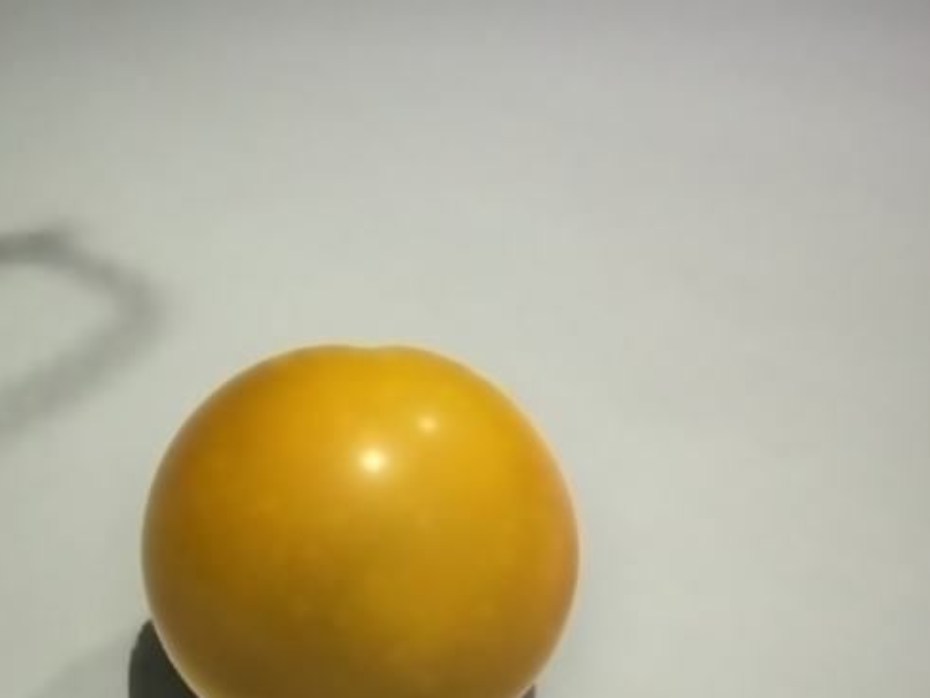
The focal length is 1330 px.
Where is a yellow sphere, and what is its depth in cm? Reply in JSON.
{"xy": [281, 574], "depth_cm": 16.4}
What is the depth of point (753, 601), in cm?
22.9
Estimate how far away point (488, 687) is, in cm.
17.4
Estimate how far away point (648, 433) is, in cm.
26.6
